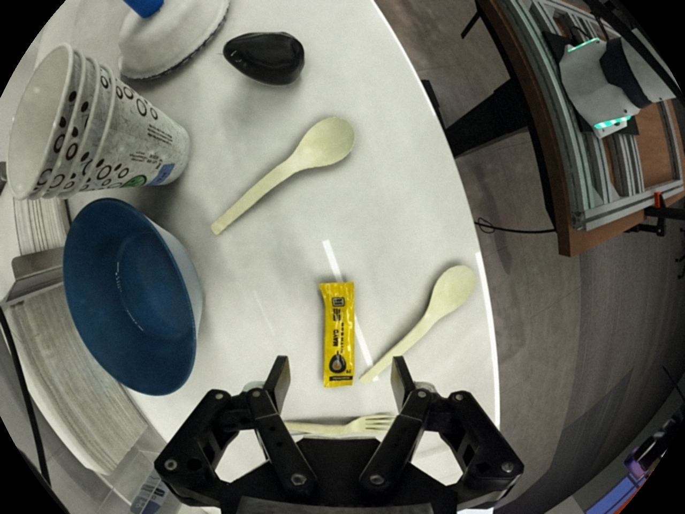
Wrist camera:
**what is distance between the spot at pixel 379,480 and the blue bowl at pixel 151,353
Measure in inches. Roughly is fine. Reply in plain English.**
My estimate is 10 inches.

**Length of the straight line joining the plastic spoon at pixel 331,131 and the yellow packet at pixel 334,334 in inches? Roughly is fine. Reply in plain English.**
Somewhere around 7 inches.

**Of the plastic spoon at pixel 331,131 and the paper cups at pixel 142,135, which sits deeper in the scene? Reply in plain English.**
I'd go with the plastic spoon.

**How far back from the lens is the spot at pixel 264,409 in inches? Roughly is fine. Reply in plain English.**
I'd say 4 inches.

**Could you estimate how far the spot at pixel 289,424 is from the camera in inches? Roughly is fine. Reply in plain English.**
The camera is 10 inches from the spot at pixel 289,424.

**please estimate depth for the yellow packet at pixel 334,334
Measure in inches. Roughly is fine. Reply in plain English.**
I'd estimate 9 inches.

